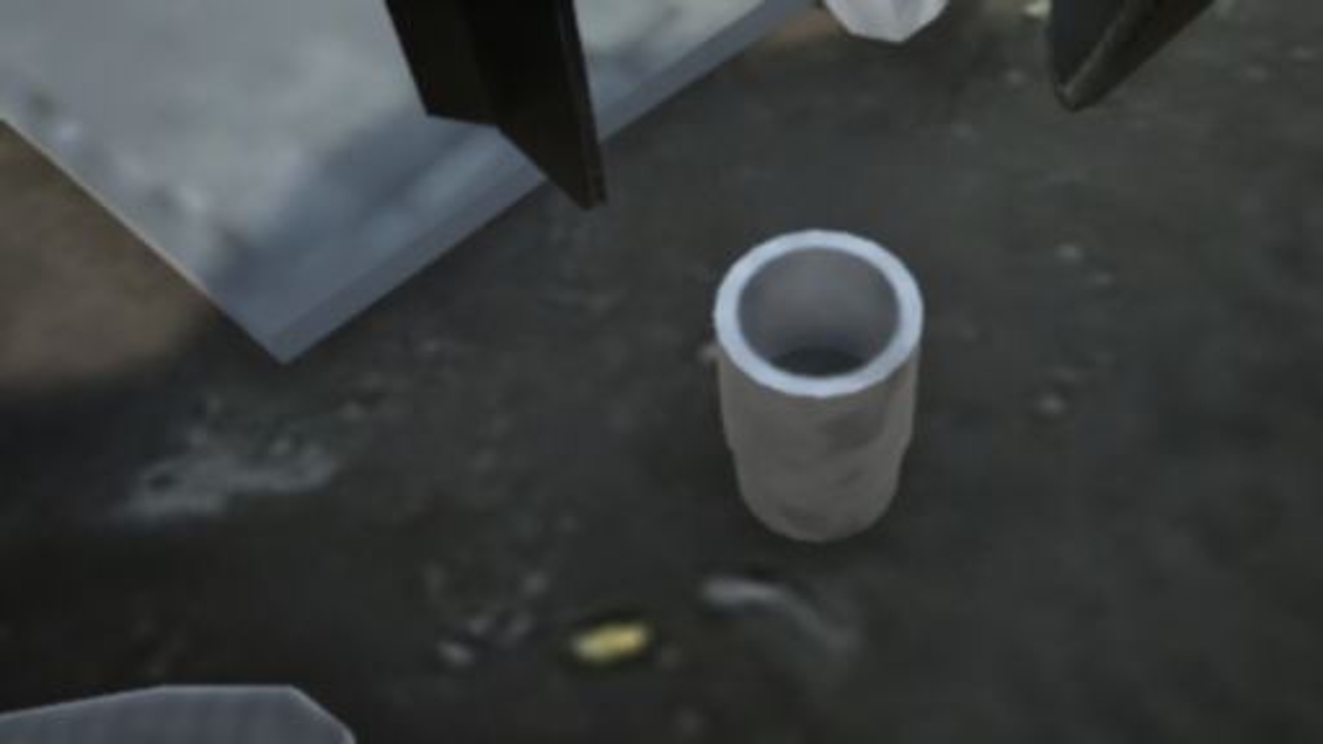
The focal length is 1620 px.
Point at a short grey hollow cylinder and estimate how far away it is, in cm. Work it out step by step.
Location: (843, 409)
Endpoints: (718, 376), (914, 395)
Span in pixels = √((914 − 718)² + (395 − 376)²) = 197 px
Physical span ≈ 2.6 cm
Depth = focal length × physical span / span in pixels = 1620 × 2.6 / 197 = 21.4 cm
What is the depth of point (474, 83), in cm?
11.9
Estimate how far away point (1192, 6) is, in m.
0.133
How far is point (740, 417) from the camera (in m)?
0.216
